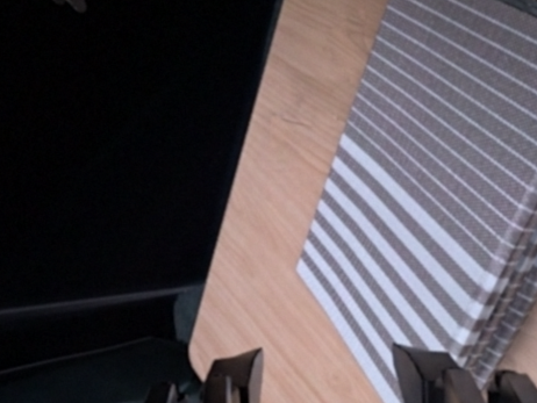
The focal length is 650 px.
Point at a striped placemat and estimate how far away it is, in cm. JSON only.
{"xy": [485, 141], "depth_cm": 43.1}
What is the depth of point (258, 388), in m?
0.209
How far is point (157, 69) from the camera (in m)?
1.554
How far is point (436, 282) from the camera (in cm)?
46.8
